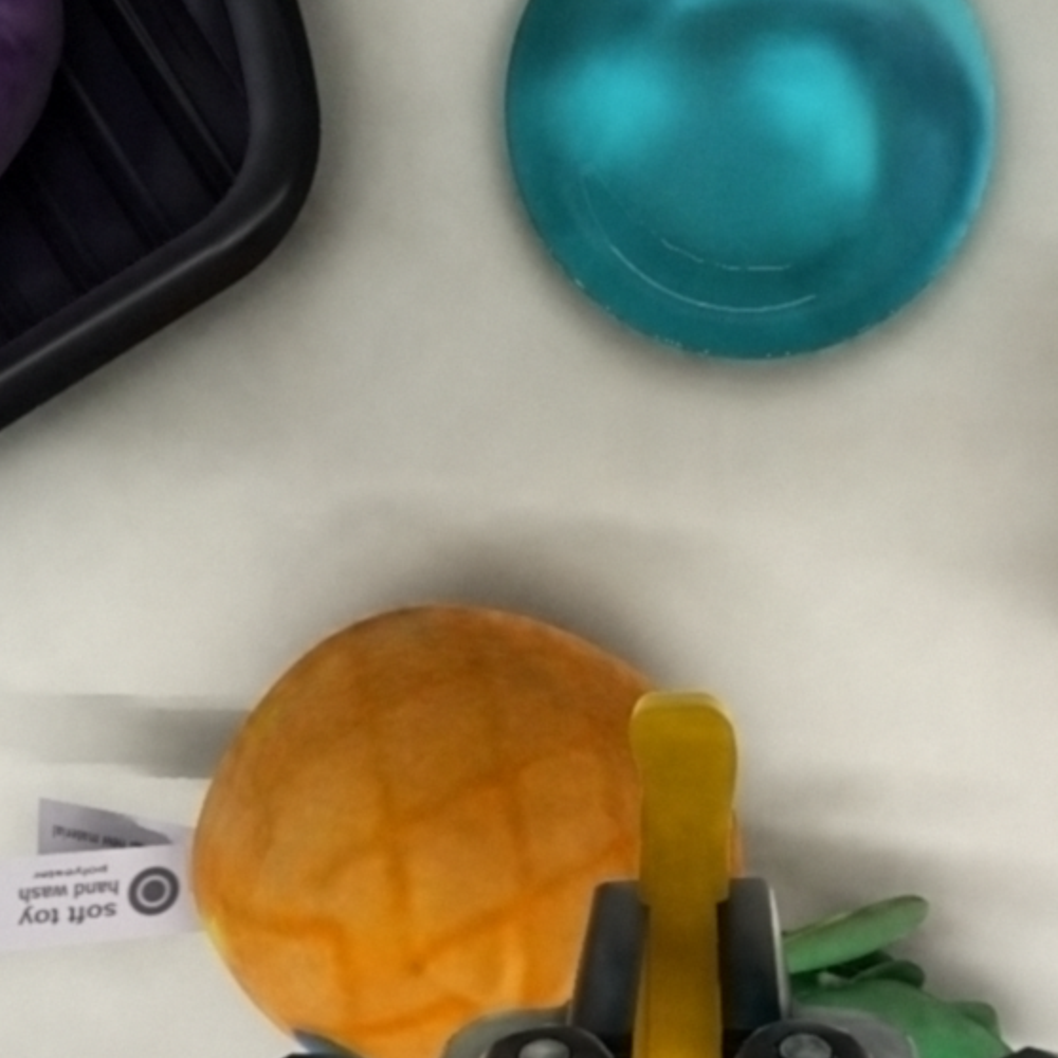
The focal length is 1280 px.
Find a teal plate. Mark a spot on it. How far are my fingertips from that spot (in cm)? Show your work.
Where the fingertips would meet: at (680, 962), depth ≈ 15.7 cm
Teal plate: at (780, 61), depth ≈ 27.6 cm
Forward = object depth - fingertip depth = 27.6 - 15.7 = 11.9 cm
Right of the fingertips ≈ 2.0 cm
Down from the fingertips ≈ -14.1 cm
Distance = √(forward² + right² + down²) = √(11.9² + 2.0² + (-14.1)²) = 18.6 cm
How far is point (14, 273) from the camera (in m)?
0.27
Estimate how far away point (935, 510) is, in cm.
28.0
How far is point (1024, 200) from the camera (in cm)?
28.0
